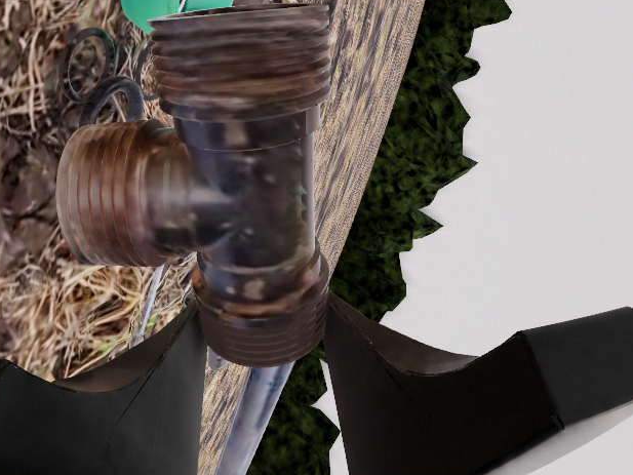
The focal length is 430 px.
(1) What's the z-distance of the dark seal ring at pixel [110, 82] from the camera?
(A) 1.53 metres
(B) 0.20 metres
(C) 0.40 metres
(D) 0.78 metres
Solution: (B) 0.20 metres
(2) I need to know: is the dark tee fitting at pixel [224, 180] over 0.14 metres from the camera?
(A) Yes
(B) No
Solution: (B) No
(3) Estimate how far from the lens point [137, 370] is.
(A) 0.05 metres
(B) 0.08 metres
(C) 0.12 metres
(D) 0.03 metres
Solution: (B) 0.08 metres
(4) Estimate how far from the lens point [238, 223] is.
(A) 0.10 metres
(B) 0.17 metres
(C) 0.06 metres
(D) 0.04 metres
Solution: (A) 0.10 metres
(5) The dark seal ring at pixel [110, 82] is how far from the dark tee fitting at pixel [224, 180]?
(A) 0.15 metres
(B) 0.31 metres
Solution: (A) 0.15 metres
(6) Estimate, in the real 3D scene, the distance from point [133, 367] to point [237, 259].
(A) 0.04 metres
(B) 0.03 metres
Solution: (A) 0.04 metres
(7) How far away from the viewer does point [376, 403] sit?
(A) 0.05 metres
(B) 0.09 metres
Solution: (B) 0.09 metres
